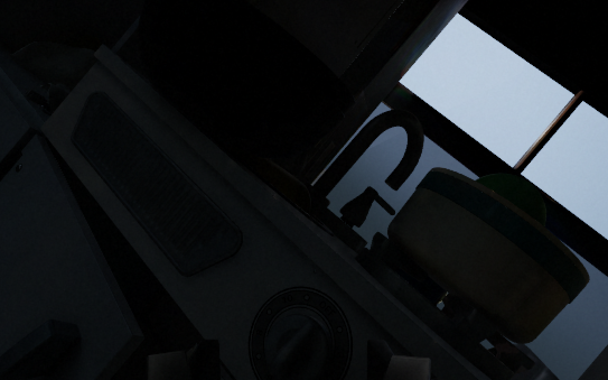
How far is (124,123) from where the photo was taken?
1.117 ft

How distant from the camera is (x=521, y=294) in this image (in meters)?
0.264

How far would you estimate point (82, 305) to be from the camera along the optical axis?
0.254m

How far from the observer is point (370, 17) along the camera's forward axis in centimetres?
60.3

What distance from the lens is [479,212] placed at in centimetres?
27.1

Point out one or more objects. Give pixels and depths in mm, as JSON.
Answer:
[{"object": "white pot", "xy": [489, 262], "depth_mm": 264}, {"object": "black bowl", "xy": [290, 116], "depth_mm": 294}]

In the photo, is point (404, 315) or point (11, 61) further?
point (11, 61)

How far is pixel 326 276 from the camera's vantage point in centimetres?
24.9

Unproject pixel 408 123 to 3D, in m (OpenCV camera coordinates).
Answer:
(0.121, -0.077, 0.532)

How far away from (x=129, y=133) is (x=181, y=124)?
5.0 cm

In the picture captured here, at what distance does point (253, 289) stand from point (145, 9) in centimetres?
19.4

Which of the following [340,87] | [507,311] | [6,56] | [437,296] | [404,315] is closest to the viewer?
[404,315]

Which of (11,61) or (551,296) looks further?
(11,61)

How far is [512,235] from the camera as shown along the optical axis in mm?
263

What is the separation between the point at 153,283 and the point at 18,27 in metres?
0.357

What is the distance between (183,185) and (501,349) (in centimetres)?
24.2

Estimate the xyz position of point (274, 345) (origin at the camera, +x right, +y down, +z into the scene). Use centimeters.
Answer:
(-1.5, 8.0, 23.6)

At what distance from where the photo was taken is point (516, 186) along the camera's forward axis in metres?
0.324
